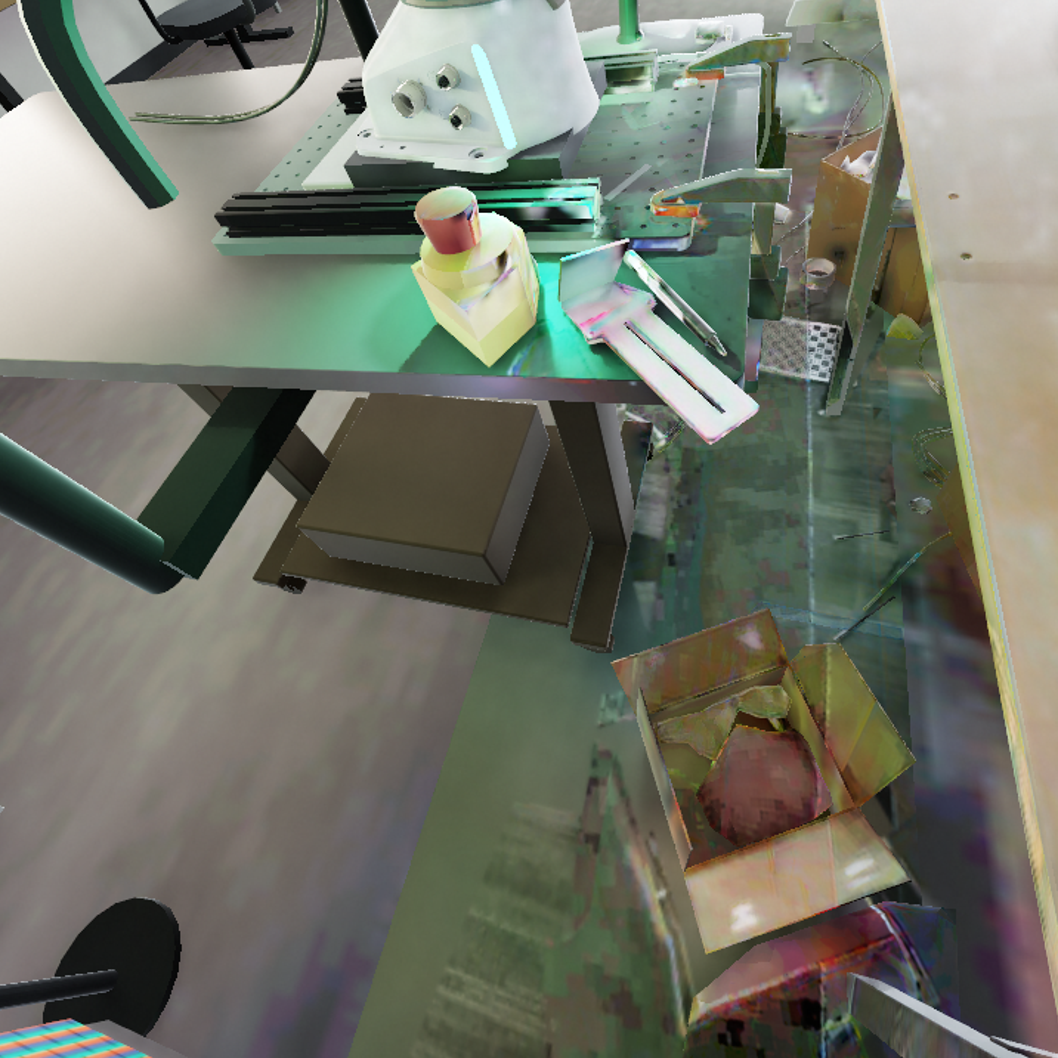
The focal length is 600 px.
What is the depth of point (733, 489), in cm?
135.8
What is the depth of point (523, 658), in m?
1.210
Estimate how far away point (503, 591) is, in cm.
115.9
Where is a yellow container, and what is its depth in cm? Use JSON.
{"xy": [497, 285], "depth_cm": 40.0}
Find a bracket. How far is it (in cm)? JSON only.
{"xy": [588, 274], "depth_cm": 44.3}
